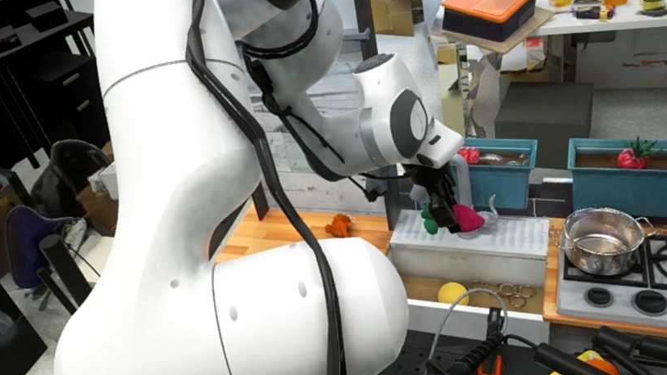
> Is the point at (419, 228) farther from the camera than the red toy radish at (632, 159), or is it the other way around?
The point at (419, 228).
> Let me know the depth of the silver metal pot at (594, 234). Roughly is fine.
1.1 m.
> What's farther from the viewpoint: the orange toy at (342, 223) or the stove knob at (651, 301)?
The orange toy.
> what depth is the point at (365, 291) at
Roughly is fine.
0.4 m.
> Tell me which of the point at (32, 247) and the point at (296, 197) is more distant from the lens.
The point at (32, 247).
